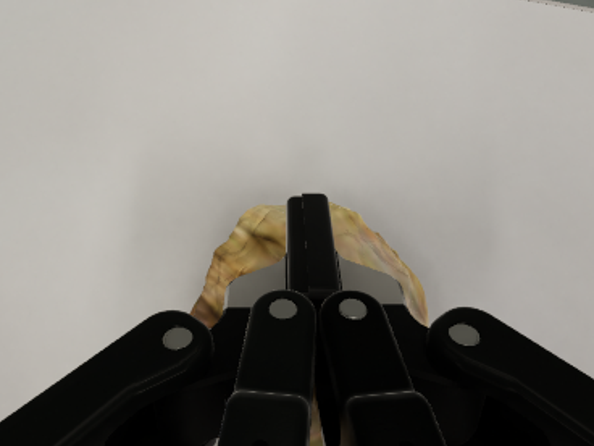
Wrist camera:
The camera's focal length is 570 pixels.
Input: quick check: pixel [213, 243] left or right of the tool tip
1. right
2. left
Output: 2
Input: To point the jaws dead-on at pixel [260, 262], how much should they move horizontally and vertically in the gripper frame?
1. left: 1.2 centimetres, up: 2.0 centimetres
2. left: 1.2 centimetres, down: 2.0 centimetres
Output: 2
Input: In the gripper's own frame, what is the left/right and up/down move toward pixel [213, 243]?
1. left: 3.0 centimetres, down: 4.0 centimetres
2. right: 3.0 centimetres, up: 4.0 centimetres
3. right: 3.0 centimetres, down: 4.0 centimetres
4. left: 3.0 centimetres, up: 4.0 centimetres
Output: 1
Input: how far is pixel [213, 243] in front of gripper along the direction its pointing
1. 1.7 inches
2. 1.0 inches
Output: 1
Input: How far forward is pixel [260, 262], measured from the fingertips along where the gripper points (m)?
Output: 0.008 metres
